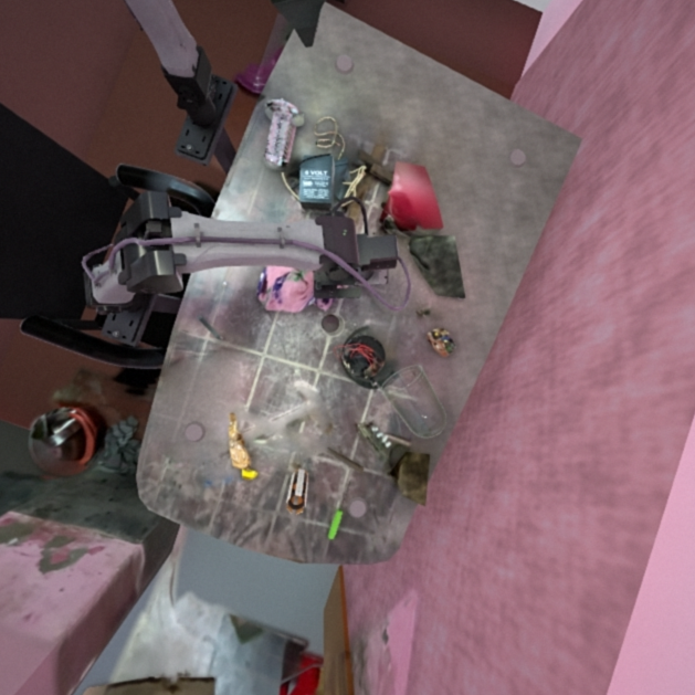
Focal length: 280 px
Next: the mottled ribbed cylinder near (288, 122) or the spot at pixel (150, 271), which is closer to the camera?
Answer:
The spot at pixel (150, 271).
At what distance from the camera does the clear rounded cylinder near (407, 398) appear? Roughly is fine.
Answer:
0.62 meters.
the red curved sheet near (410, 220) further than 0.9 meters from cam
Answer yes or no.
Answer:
No.
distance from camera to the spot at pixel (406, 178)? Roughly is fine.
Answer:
0.58 meters.
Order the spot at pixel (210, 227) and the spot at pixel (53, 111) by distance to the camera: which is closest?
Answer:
The spot at pixel (210, 227).
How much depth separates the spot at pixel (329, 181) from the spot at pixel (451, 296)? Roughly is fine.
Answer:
0.10 meters.
